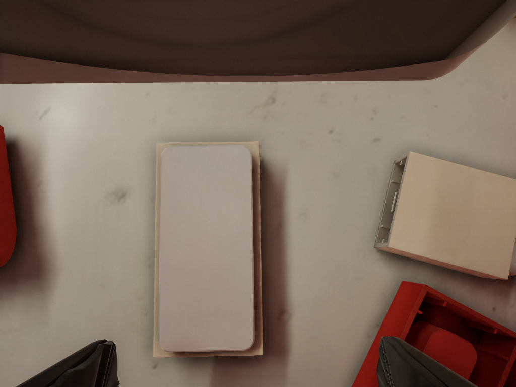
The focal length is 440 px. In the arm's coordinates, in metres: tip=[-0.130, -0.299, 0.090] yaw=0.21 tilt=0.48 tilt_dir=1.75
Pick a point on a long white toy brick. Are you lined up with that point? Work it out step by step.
Long white toy brick: at (194, 291)
Going straight down, the gripper lands at: (249, 343)
Offset right in the image ≈ -0.015 m
Offset up in the image ≈ 0.015 m
Image right, in the arm's axes = (cos(yaw), sin(yaw)) = (cos(0.21), sin(0.21)) = (0.978, 0.208)
Image up, in the arm's axes = (-sin(yaw), cos(yaw)) = (-0.208, 0.978)
Move = offset right × image right + offset up × image up = -0.015 × (0.978, 0.208) + 0.015 × (-0.208, 0.978) = (-0.018, 0.012) m
Target = tip + move = (-0.130, -0.299) + (-0.018, 0.012) = (-0.148, -0.287) m
Distance to move = √((-0.018)² + 0.012²) = 0.022 m
Lined up (within 0.02 m)? 0.022 ≥ 0.02, so no
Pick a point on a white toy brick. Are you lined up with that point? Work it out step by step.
White toy brick: at (428, 200)
Going straight down, the gripper lands at: (249, 343)
Offset right in the image ≈ 0.056 m
Offset up in the image ≈ 0.042 m
Image right, in the arm's axes = (cos(yaw), sin(yaw)) = (cos(0.21), sin(0.21)) = (0.978, 0.208)
Image up, in the arm's axes = (-sin(yaw), cos(yaw)) = (-0.208, 0.978)
Move = offset right × image right + offset up × image up = 0.056 × (0.978, 0.208) + 0.042 × (-0.208, 0.978) = (0.046, 0.053) m
Target = tip + move = (-0.130, -0.299) + (0.046, 0.053) = (-0.084, -0.246) m
Distance to move = √(0.046² + 0.053²) = 0.070 m
Lined up (within 0.02 m)? 0.070 ≥ 0.02, so no
